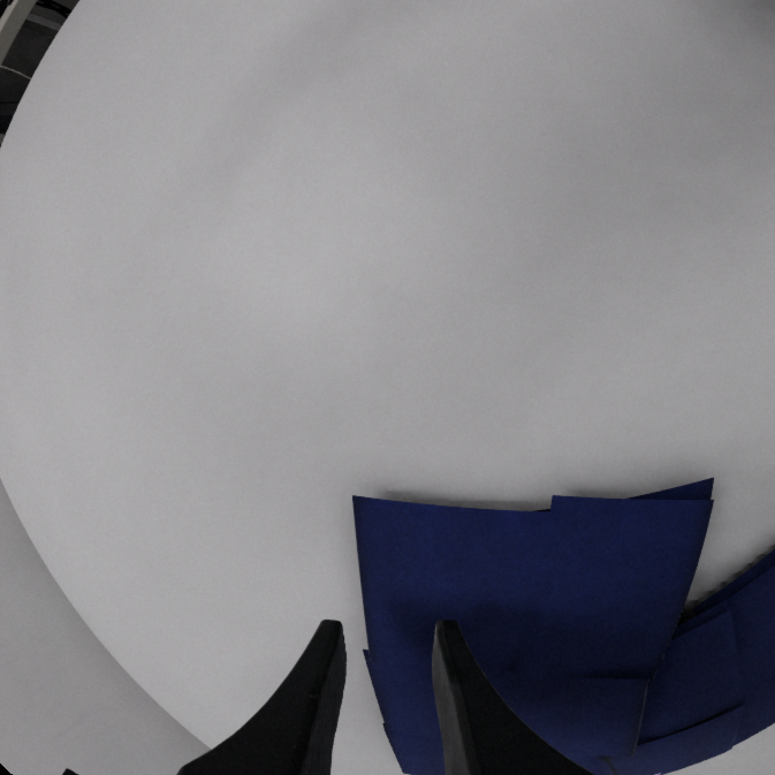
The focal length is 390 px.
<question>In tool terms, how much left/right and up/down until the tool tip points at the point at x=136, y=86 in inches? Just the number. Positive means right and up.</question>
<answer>-5.2, 8.7</answer>
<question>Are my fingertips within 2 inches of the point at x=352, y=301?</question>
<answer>no</answer>
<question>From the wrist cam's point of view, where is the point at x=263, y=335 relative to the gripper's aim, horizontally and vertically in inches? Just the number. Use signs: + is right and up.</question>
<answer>-1.8, 3.5</answer>
